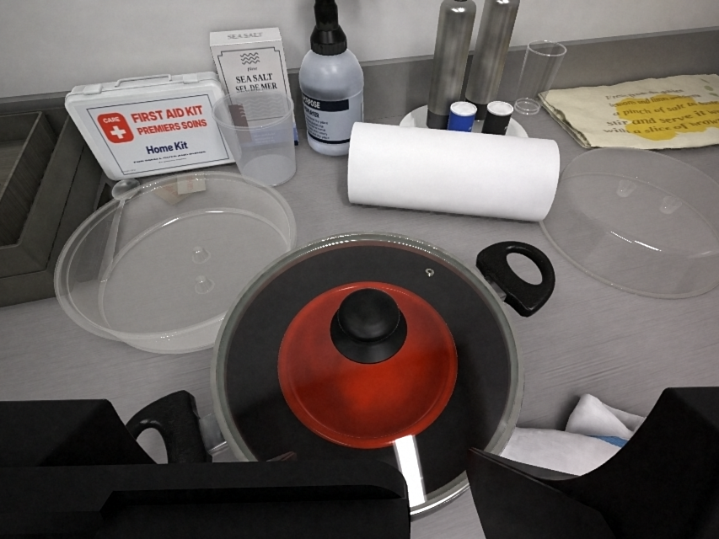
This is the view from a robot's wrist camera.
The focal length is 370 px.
Query: distance from camera to the clear cup at pixel column 248, row 122? I need it in mm. Answer in a sentence.
Result: Looking through the camera, the clear cup at pixel column 248, row 122 is about 605 mm away.
Query: Depth estimate for the clear round container at pixel column 618, row 213, please. I need it in mm. Answer in a sentence.
Result: The camera's distance to the clear round container at pixel column 618, row 213 comes out to 456 mm.
Query: Are the camera and the paper towel roll at pixel column 388, row 166 less than 300 mm apart?
Result: no
Query: Which one is more distant from the lens: the patterned beige cloth at pixel column 591, row 125 or the spot at column 119, row 36? Answer in a sentence.
Result: For the patterned beige cloth at pixel column 591, row 125 versus the spot at column 119, row 36, the deeper object is the patterned beige cloth at pixel column 591, row 125.
Query: Can you tell if the spot at column 435, row 203 is more than 300 mm away from the camera?
Result: yes
Query: distance camera the spot at column 448, row 185
I need it in mm. Answer in a sentence.
Result: The depth at the spot at column 448, row 185 is 497 mm.
Query: depth of the spot at column 391, row 313
I need it in mm. Answer in a sentence.
Result: The picture puts the spot at column 391, row 313 at a depth of 266 mm.
